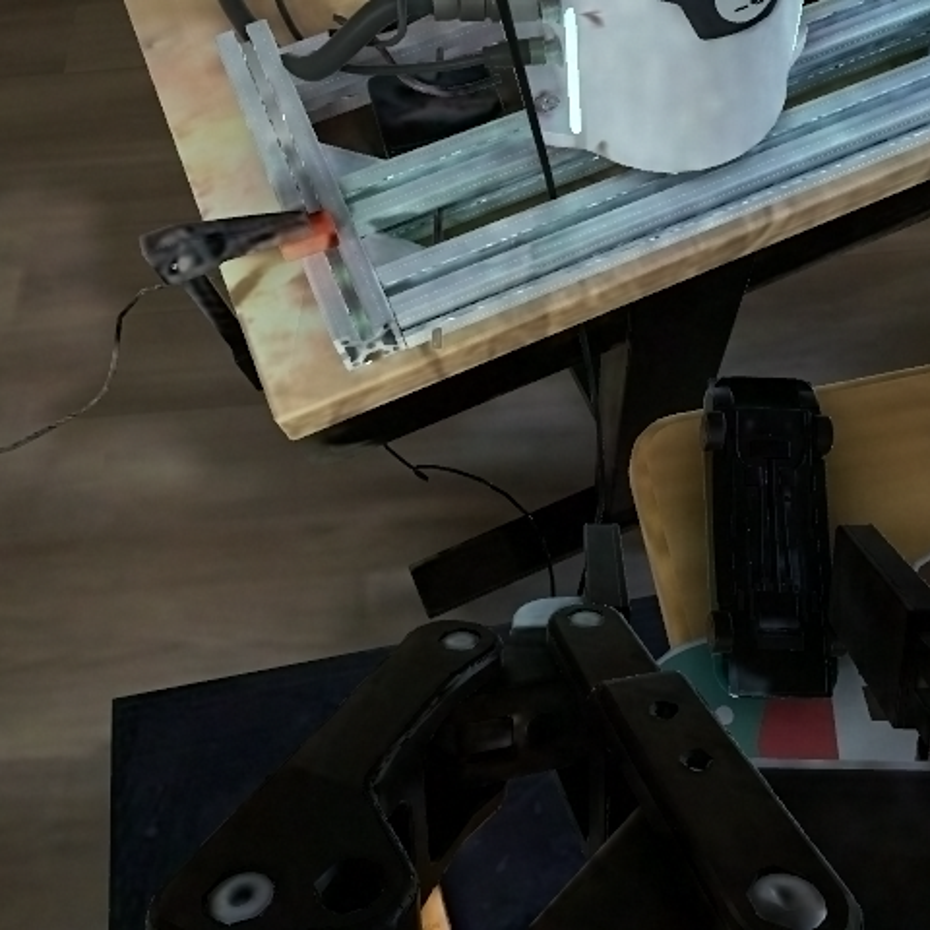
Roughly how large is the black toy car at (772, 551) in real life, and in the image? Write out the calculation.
Actual size ≈ 6.8 cm
Edges: (767, 377), (777, 699)
Size in the image = √((777 − 767)² + (699 − 377)²) = 322 px
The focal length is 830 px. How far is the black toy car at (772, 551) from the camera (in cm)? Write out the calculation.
Distance from the camera = focal length × actual size ÷ size in the image = 830 × 6.8 ÷ 322 = 17.5 cm
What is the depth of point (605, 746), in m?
0.097
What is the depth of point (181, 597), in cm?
116.5
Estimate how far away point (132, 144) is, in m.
1.484
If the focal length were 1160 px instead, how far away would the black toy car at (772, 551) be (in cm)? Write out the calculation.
Distance from the camera = focal length × actual size ÷ size in the image = 1160 × 6.8 ÷ 322 = 24.5 cm
